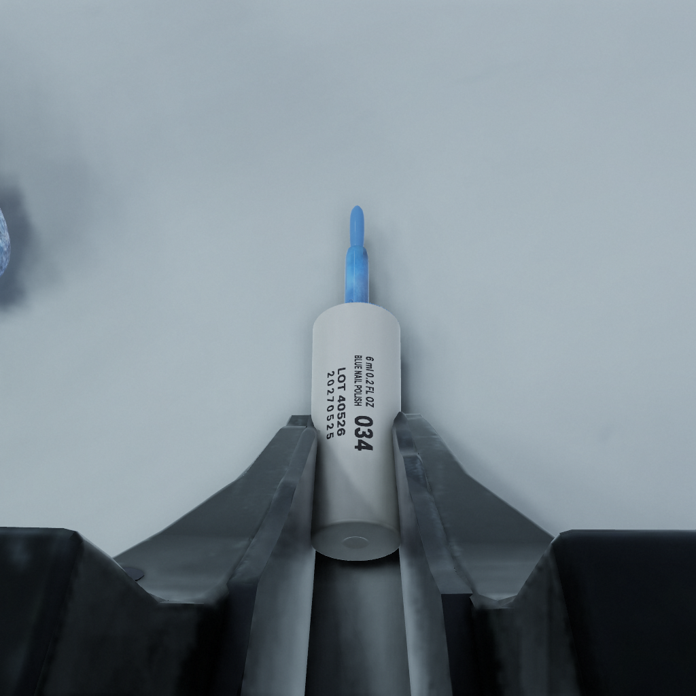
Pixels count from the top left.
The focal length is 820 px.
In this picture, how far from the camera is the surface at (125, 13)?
24.7 cm

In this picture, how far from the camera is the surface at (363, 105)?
21.6 cm

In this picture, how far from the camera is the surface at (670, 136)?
20.4 cm

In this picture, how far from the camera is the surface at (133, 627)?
4.4 cm

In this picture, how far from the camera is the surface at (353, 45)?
23.2 cm

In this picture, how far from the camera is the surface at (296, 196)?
19.6 cm

